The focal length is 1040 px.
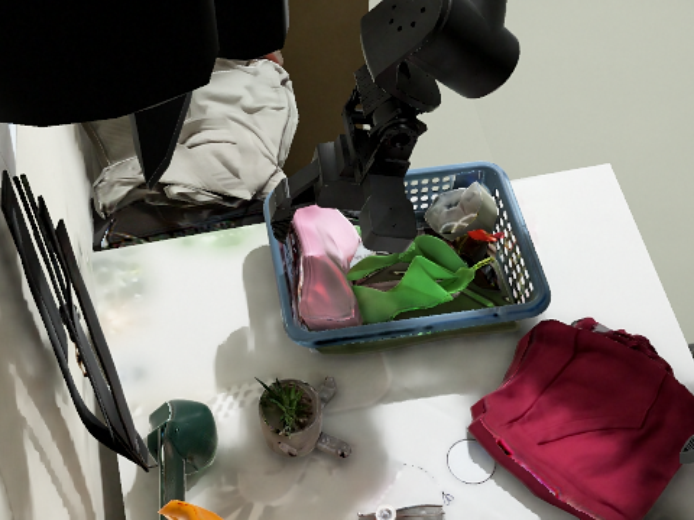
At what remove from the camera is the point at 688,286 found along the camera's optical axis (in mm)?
2038

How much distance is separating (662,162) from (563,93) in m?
0.274

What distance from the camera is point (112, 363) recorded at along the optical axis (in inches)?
33.87

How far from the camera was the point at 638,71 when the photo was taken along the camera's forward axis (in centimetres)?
237.3

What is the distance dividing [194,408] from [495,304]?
0.367m

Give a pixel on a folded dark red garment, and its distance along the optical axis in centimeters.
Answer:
(581, 449), 109.1 centimeters

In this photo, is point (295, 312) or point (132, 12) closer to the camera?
point (132, 12)

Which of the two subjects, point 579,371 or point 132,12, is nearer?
point 132,12

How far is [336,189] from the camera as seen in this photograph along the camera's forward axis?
107.2cm

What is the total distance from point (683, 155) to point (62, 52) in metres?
1.915

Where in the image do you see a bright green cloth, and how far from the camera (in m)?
(441, 257), 1.189 m

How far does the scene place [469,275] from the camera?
3.793ft

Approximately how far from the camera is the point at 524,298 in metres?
1.195

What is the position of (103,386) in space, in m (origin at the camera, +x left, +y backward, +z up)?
(0.221, -0.944, -0.115)

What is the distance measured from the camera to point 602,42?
2.425 metres

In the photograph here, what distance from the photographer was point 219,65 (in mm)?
1585

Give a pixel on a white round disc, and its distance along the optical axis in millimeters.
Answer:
(477, 460), 1119 millimeters

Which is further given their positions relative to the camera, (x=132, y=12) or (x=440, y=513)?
(x=440, y=513)

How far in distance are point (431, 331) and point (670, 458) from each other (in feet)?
0.924

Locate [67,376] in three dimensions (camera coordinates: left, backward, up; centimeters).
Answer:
(24.2, -89.8, -10.1)
